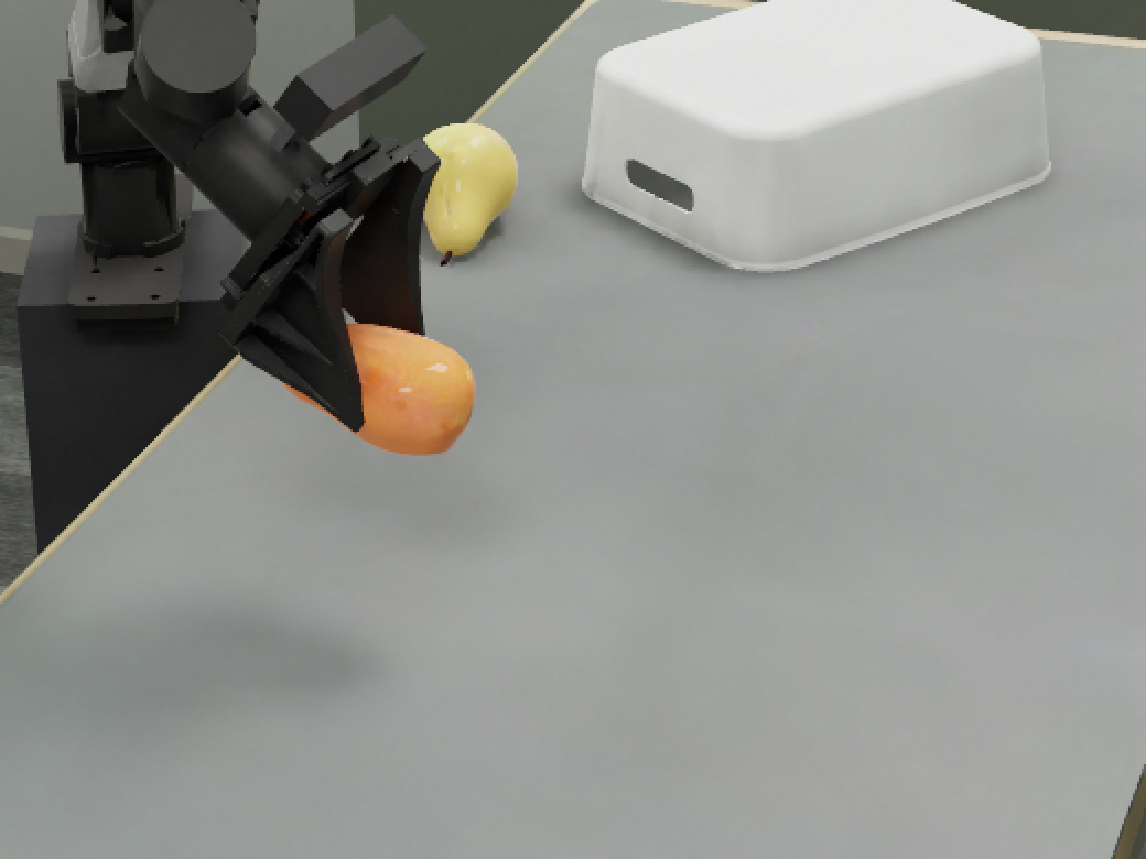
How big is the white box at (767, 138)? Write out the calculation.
Real size ≈ 30.9 cm
Edge pixels: (586, 194), (1042, 54)
Size in the image = √((1042 - 586)² + (194 - 54)²) = 477 px
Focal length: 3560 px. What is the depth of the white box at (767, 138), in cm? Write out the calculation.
Distance = focal length × real size / size in the image = 3560 × 30.9 / 477 = 230.6 cm
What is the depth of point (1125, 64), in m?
2.528
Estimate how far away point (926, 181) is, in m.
2.287
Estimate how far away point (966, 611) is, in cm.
185.6
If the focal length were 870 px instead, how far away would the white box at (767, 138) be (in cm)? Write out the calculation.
Distance = focal length × real size / size in the image = 870 × 30.9 / 477 = 56.4 cm
